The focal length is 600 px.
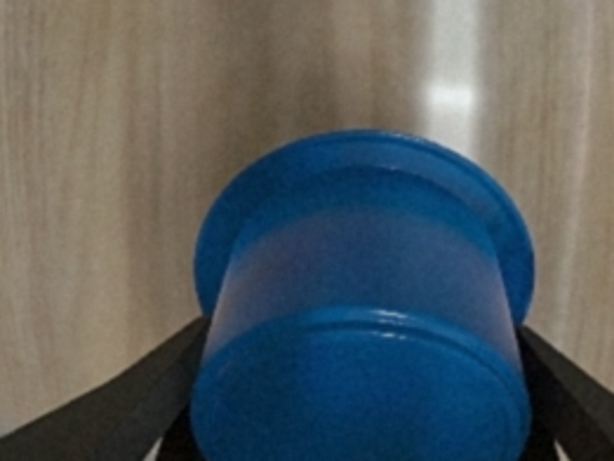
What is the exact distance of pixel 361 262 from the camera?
92 mm

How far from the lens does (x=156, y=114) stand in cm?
21.3

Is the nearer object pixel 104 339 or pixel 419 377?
pixel 419 377

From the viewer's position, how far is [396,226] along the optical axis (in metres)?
0.10

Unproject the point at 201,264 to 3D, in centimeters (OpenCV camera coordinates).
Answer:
(-2.4, 0.8, 13.5)

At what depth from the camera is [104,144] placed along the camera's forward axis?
0.22m

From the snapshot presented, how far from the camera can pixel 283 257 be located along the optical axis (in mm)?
100

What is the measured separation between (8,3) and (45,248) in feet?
0.33

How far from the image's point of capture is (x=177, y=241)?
22.3 centimetres

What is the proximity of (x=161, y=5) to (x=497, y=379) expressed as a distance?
6.98 inches

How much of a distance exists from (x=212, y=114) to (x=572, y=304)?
15.2 cm

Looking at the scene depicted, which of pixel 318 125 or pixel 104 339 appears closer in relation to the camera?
pixel 318 125

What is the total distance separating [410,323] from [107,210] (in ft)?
0.55

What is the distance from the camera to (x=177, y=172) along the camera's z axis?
21.7 cm

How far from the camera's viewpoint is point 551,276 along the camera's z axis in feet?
0.69

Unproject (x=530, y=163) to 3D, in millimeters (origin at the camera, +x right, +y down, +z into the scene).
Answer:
(79, -24, 203)

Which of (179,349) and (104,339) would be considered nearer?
(179,349)
